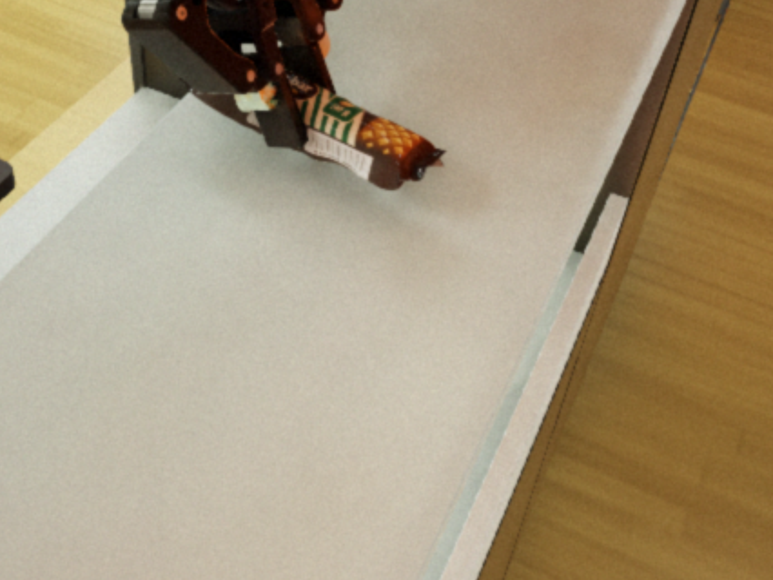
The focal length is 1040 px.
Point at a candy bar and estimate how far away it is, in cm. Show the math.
Location: (325, 113)
Endpoints: (341, 164), (368, 110)
Size in pixels = √((368 − 341)² + (164 − 110)²) = 60 px
Real size ≈ 2.9 cm
Depth = focal length × real size ÷ size in pixels = 1040 × 2.9 ÷ 60 = 50.3 cm
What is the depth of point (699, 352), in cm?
218.2
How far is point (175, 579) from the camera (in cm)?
35.6
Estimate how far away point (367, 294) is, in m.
0.456
